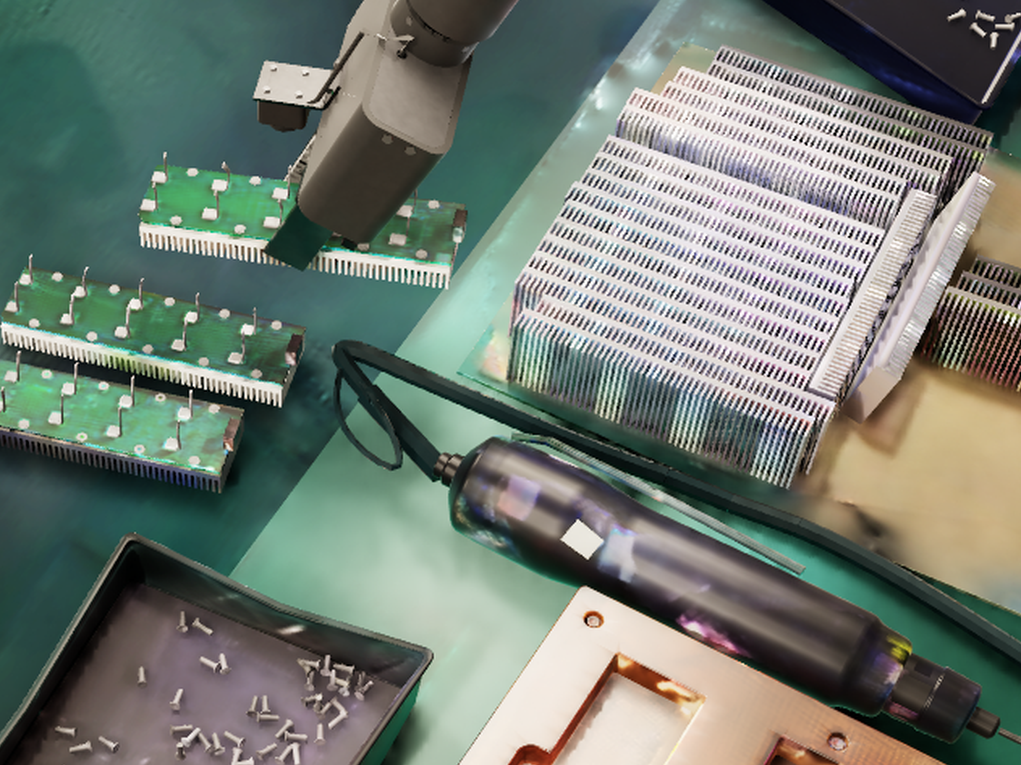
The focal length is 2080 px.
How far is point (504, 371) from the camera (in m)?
1.15
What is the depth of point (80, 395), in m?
1.12
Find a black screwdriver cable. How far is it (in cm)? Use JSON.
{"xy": [364, 353], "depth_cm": 110.2}
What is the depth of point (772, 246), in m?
1.14
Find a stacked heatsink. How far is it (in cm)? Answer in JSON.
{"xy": [583, 316], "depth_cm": 111.1}
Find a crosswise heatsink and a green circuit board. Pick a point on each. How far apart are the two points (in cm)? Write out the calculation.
Crosswise heatsink: pixel (869, 298), depth ≈ 111.1 cm
Green circuit board: pixel (183, 214), depth ≈ 108.7 cm
Offset in the image plane ≈ 36.8 cm
Depth offset = 111.1 − 108.7 = 2.4 cm
Total distance = √(offset in the image plane² + depth offset²) = √(36.8² + 2.4²) = 36.9 cm
